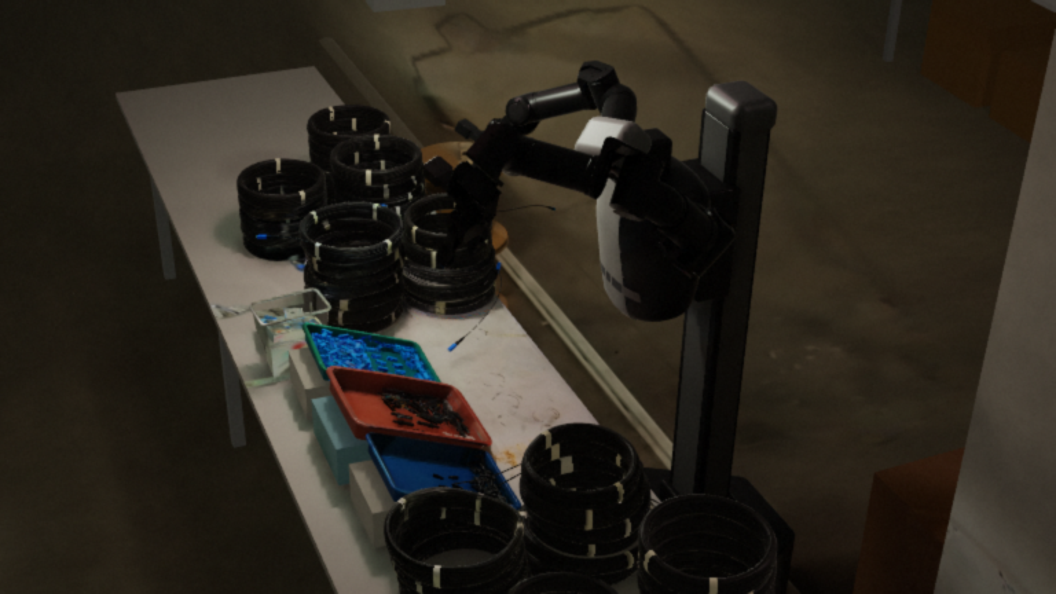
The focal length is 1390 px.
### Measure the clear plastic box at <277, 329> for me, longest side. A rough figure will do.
0.2 m

